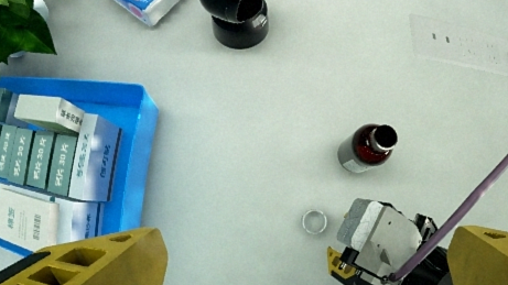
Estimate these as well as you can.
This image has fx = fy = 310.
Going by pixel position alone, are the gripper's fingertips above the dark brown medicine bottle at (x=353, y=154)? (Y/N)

N.

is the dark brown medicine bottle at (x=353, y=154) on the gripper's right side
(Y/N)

Y.

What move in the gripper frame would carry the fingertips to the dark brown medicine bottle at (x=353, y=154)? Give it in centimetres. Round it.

6 centimetres to the right; 9 centimetres down; 23 centimetres forward.

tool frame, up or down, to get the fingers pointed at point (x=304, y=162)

Down.

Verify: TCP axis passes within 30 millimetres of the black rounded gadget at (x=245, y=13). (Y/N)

N.

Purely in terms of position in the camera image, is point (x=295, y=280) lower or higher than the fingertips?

Lower.

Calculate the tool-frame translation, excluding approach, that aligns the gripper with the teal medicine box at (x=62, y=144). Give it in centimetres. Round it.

28 centimetres to the left; 6 centimetres down.

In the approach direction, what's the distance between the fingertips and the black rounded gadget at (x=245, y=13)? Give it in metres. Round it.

~0.34 metres.

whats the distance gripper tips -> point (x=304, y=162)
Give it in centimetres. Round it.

~31 centimetres.

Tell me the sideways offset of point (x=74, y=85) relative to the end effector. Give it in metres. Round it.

0.29 metres to the left.

